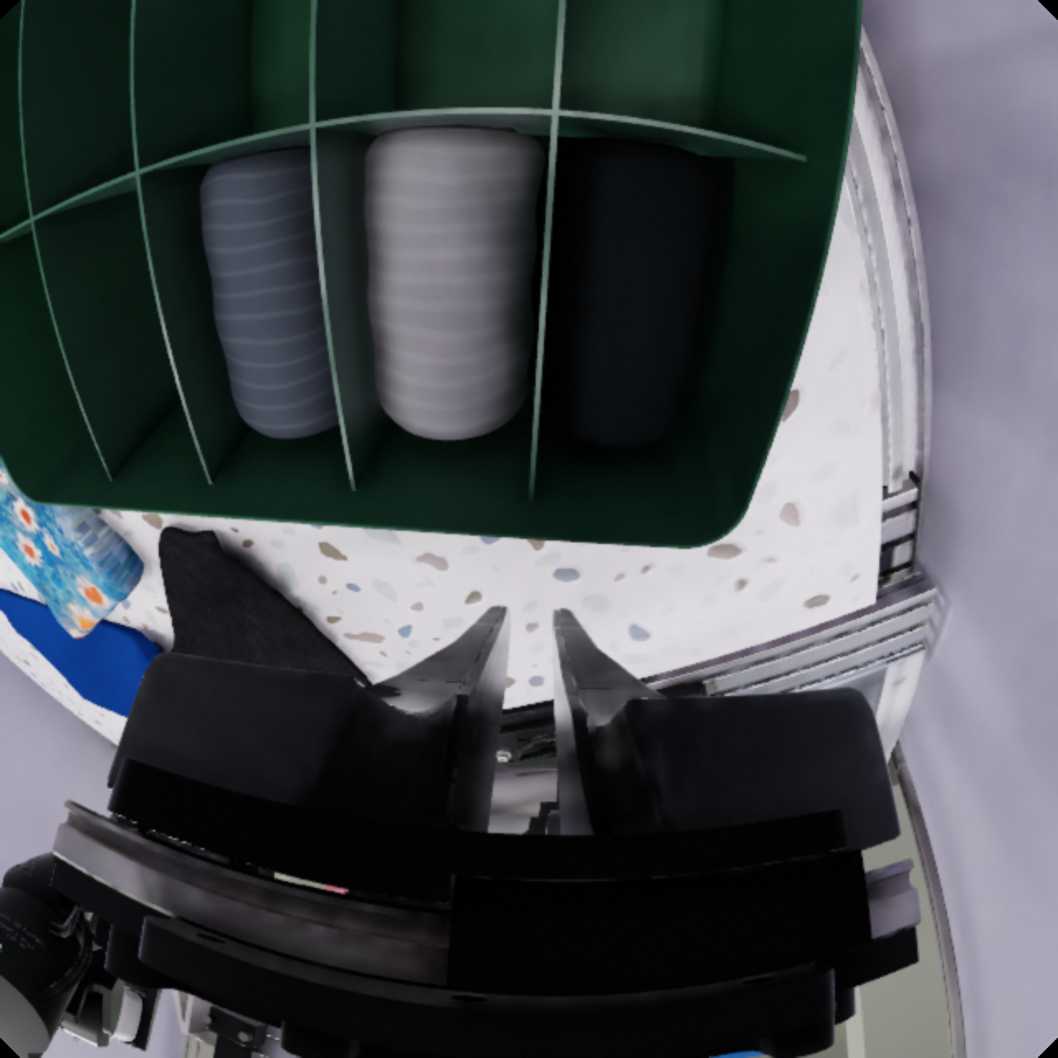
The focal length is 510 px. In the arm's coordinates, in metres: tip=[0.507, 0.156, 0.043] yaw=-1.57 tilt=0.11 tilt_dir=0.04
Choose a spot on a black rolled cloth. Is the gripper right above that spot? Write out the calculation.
Black rolled cloth: at (619, 354)
Spot straight below the gripper: (539, 420)
Offset right in the picture ≈ 0.026 m
Offset up in the picture ≈ 0.055 m
Picture right, in the arm's axes = (cos(yaw), sin(yaw)) = (cos(-1.57), sin(-1.57)) = (0.001, -1.000)
Picture up, in the arm's axes = (-sin(yaw), cos(yaw)) = (1.000, 0.001)
Move = offset right * picture right + offset up * picture up = 0.026 * (0.001, -1.000) + 0.055 * (1.000, 0.001) = (0.055, -0.026) m
New position = tip + move = (0.507, 0.156) + (0.055, -0.026) = (0.562, 0.130) m
Length of the move = sqrt(0.055^2 + (-0.026)^2) = 0.061 m
Lined up (within 0.02 m)? 0.061 >= 0.02, so no
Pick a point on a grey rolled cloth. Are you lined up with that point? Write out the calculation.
Grey rolled cloth: at (463, 352)
Spot straight below the gripper: (539, 420)
Offset right in the picture ≈ -0.021 m
Offset up in the picture ≈ 0.055 m
Picture right, in the arm's axes = (cos(yaw), sin(yaw)) = (cos(-1.57), sin(-1.57)) = (0.001, -1.000)
Picture up, in the arm's axes = (-sin(yaw), cos(yaw)) = (1.000, 0.001)
Move = offset right * picture right + offset up * picture up = -0.021 * (0.001, -1.000) + 0.055 * (1.000, 0.001) = (0.055, 0.021) m
New position = tip + move = (0.507, 0.156) + (0.055, 0.021) = (0.562, 0.177) m
Length of the move = sqrt(0.055^2 + 0.021^2) = 0.059 m
Lined up (within 0.02 m)? 0.059 >= 0.02, so no
